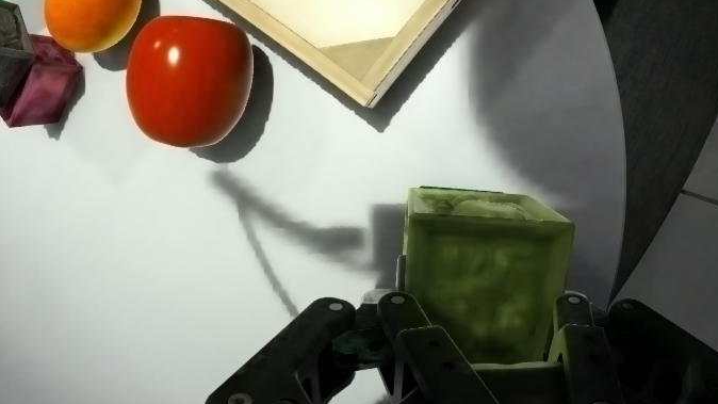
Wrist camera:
gripper approach offset of the orange fruit = 5.0 cm
the red apple from gripper fingertips = 15.5 cm
alignment offset from the gripper axis to the orange fruit = left: 20.3 cm / up: 14.2 cm
